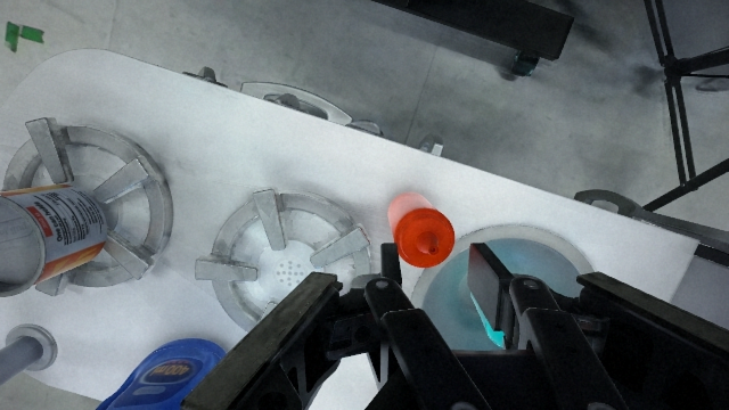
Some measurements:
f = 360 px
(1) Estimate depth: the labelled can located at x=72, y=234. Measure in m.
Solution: about 0.242m
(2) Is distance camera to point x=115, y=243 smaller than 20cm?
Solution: no
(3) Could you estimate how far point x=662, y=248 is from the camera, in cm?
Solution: about 29.6cm
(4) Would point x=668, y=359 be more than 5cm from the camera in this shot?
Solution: yes
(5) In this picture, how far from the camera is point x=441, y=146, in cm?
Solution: about 40.4cm
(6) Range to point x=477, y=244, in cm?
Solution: about 16.1cm
